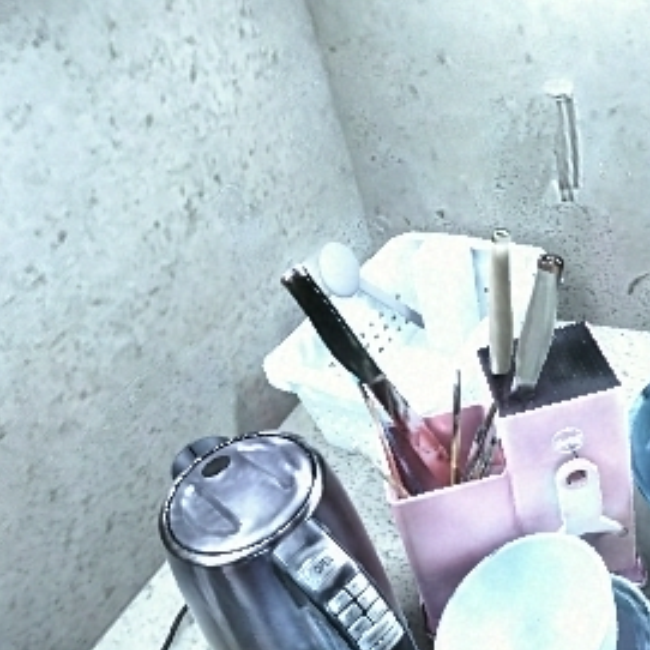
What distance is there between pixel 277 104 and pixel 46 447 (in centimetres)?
45.1

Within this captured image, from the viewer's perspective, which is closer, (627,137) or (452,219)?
(627,137)

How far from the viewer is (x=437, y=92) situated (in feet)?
2.827

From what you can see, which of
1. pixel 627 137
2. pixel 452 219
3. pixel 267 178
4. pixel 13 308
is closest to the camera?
pixel 13 308

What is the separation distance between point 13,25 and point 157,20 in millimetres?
148

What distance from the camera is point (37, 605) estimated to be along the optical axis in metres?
0.716

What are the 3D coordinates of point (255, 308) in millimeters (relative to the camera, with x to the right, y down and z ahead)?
(-79, -21, 896)

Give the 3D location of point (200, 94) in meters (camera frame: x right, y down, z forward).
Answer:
(-0.126, -0.239, 0.785)

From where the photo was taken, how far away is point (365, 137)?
964 millimetres

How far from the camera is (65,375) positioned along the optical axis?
706mm

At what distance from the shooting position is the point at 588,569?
54.5 cm

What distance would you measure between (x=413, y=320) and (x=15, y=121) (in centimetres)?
53.2

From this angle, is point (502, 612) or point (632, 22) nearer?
point (502, 612)

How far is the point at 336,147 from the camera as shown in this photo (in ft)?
3.221

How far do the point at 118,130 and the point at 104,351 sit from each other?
0.679 feet

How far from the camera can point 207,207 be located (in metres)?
0.814

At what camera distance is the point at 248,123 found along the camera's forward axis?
846mm
